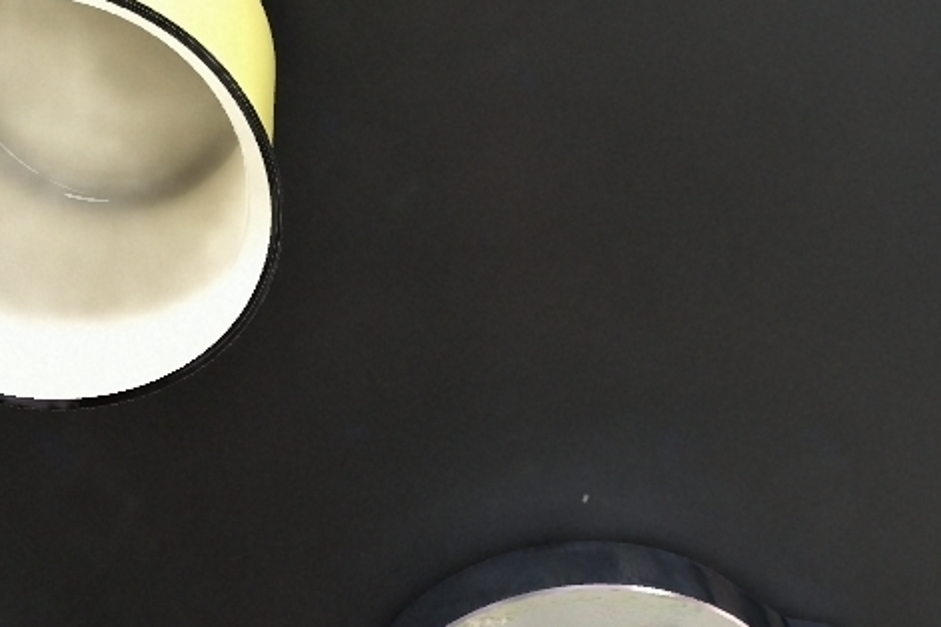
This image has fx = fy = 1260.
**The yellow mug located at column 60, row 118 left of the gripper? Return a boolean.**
True

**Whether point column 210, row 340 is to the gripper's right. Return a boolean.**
False

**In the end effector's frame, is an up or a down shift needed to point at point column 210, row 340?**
down

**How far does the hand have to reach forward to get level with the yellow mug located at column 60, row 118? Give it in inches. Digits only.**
8.0

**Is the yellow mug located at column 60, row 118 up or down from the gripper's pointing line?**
down

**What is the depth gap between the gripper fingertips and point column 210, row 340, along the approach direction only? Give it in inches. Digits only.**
5.0

